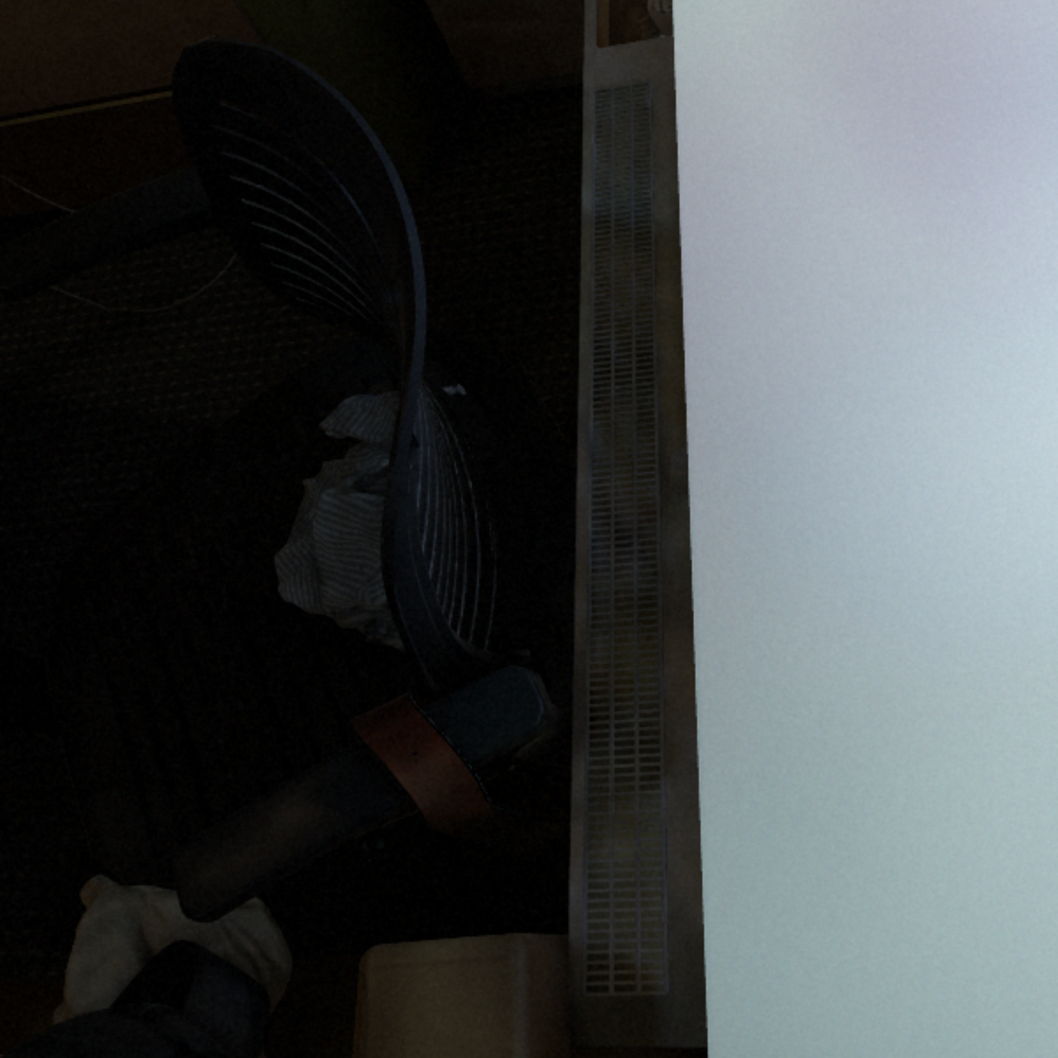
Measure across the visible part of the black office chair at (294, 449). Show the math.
Physical size ≈ 53.3 cm
Edge pixels: (237, 39), (352, 862)
Size in pixels = sqrt((352 - 237)^2 + (862 - 39)^2) = 831 px
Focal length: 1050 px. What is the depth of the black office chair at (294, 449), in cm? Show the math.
Depth = focal length * physical size / size in pixels = 1050 * 53.3 / 831 = 67.3 cm
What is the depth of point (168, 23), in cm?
144.7
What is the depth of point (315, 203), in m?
0.747
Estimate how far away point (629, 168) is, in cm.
92.9
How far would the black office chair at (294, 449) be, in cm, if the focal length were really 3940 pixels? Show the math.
Depth = focal length * physical size / size in pixels = 3940 * 53.3 / 831 = 252.7 cm
